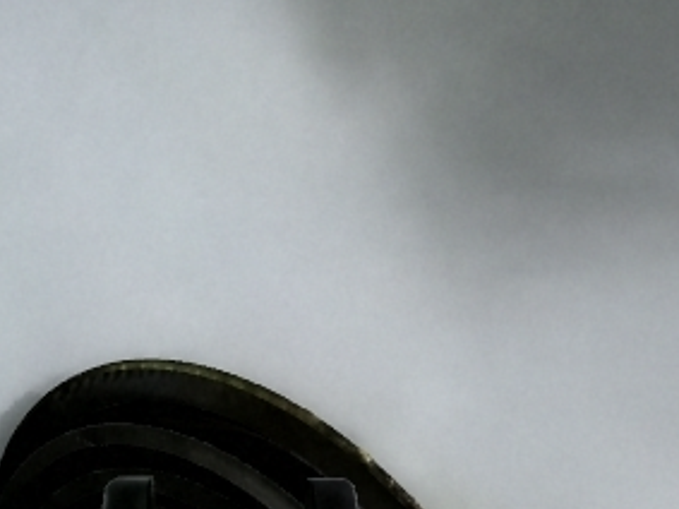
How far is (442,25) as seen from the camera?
0.203 metres

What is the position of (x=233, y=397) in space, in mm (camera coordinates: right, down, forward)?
(-36, 46, 251)

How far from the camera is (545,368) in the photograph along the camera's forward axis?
0.691ft

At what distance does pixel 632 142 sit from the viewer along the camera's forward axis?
0.627 ft

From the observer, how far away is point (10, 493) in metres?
0.295

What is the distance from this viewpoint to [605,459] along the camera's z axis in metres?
0.209

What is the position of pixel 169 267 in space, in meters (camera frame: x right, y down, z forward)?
(-0.059, 0.004, 0.256)

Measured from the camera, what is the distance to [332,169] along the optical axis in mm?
224

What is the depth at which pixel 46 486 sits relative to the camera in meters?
0.319

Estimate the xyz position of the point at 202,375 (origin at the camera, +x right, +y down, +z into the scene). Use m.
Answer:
(-0.047, 0.040, 0.255)

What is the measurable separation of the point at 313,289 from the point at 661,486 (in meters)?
0.100

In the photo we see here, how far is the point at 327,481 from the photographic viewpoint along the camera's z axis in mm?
123

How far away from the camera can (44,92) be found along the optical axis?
0.265m
